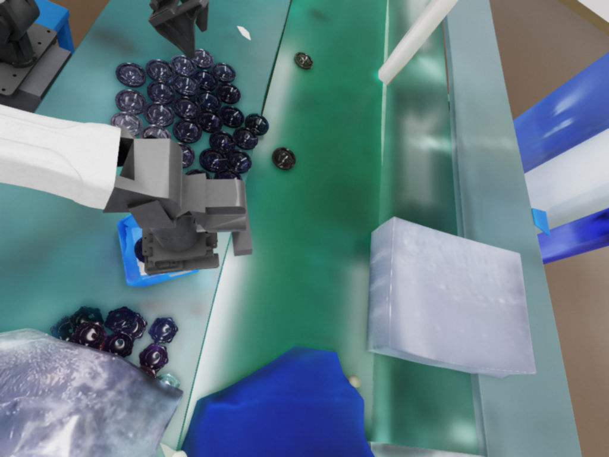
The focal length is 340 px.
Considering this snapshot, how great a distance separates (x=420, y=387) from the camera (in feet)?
2.61

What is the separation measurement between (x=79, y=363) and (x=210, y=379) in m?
0.22

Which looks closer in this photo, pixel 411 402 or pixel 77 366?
pixel 77 366

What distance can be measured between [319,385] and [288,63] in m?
0.89

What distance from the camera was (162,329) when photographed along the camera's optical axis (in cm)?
59.7

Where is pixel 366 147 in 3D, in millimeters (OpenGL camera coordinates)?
(186, 244, -1035)

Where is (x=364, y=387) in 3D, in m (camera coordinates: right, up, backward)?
(0.130, -0.344, -0.743)

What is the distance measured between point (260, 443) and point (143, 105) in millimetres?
721

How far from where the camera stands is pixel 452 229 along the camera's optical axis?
41.22 inches

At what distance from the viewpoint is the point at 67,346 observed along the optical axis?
1.699 ft

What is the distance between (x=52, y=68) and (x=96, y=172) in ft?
2.06

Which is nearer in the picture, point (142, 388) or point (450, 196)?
point (142, 388)

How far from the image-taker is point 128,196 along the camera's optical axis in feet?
1.02

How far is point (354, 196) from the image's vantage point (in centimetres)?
94.2

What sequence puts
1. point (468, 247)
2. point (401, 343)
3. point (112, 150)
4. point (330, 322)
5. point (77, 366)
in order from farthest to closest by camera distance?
point (468, 247) > point (330, 322) > point (401, 343) > point (77, 366) > point (112, 150)

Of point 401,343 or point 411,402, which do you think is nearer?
point 401,343

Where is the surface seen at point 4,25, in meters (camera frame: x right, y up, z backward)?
(-0.511, 0.346, -0.582)

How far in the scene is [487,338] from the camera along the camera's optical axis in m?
0.79

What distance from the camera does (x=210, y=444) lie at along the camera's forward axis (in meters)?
0.58

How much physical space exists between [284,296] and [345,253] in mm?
202

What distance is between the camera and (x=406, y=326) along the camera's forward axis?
0.72 metres

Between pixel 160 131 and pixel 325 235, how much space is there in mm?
444

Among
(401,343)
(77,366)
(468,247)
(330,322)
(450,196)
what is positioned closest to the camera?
(77,366)
